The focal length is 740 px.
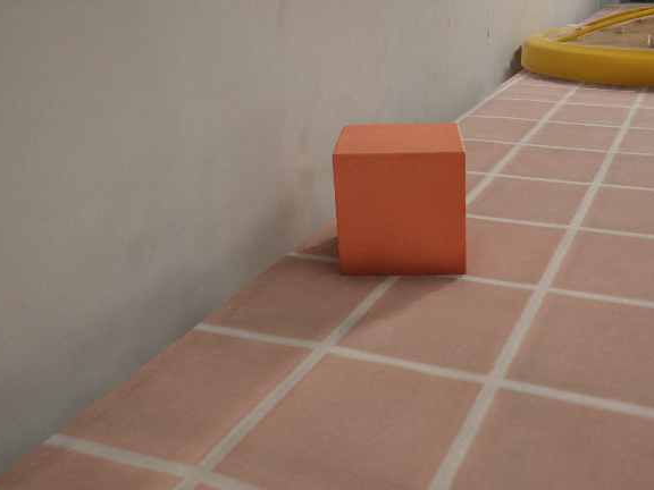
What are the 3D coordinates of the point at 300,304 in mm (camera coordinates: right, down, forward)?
(-7, 15, 189)

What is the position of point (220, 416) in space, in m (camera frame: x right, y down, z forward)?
(-0.020, 0.033, 0.144)

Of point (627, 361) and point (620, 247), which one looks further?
point (620, 247)

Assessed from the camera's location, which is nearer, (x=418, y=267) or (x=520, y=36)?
(x=418, y=267)

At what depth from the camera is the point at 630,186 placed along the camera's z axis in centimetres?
26.3

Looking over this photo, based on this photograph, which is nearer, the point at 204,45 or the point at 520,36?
the point at 204,45

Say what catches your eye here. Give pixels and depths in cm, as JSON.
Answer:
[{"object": "orange cube", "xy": [426, 207], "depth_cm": 19.4}]

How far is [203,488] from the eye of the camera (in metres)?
0.124

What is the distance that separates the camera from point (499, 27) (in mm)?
484

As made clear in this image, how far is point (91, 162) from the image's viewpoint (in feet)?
0.522

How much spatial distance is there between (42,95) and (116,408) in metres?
0.063

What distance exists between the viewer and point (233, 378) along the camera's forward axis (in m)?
0.158

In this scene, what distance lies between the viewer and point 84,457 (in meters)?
0.136

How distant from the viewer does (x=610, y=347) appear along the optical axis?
160 millimetres

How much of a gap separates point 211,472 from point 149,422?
0.022m

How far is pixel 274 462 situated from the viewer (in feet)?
0.427

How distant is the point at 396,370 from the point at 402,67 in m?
0.199

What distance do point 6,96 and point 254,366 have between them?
0.236 ft
